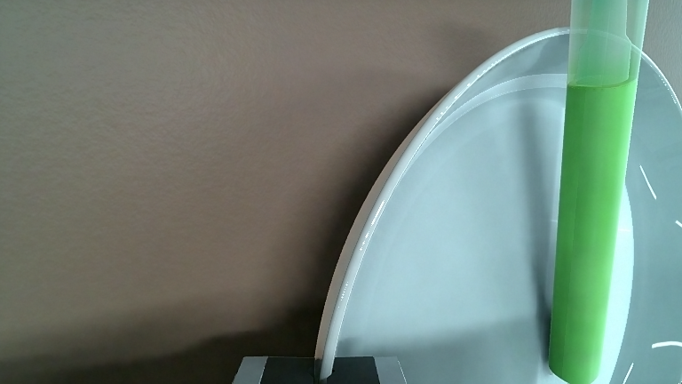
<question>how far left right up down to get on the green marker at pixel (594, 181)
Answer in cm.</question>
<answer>right by 7.3cm, then up by 4.2cm</answer>
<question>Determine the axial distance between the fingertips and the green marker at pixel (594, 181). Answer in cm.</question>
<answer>2.2cm</answer>
